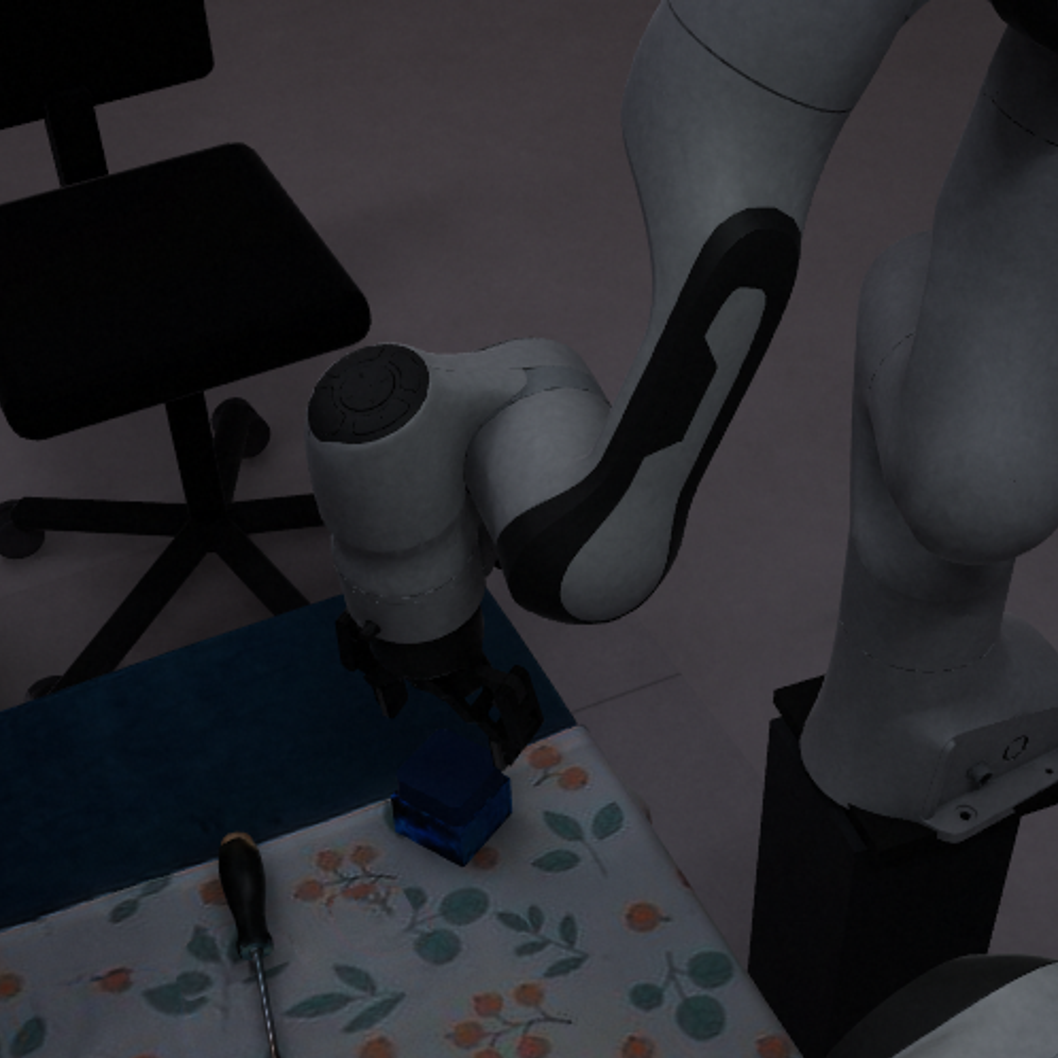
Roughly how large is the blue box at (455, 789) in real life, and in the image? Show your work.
True size ≈ 8.5 cm
Edges: (424, 847), (479, 745)
Size in pixels = sqrt((479 - 424)^2 + (847 - 745)^2) = 116 px
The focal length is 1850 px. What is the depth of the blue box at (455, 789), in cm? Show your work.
Depth = focal length * true size / size in pixels = 1850 * 8.5 / 116 = 135.6 cm
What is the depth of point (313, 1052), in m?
1.218
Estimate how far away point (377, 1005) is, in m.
1.242
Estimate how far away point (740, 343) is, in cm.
93.8
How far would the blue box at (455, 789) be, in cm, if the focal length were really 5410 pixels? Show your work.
Depth = focal length * true size / size in pixels = 5410 * 8.5 / 116 = 396.4 cm
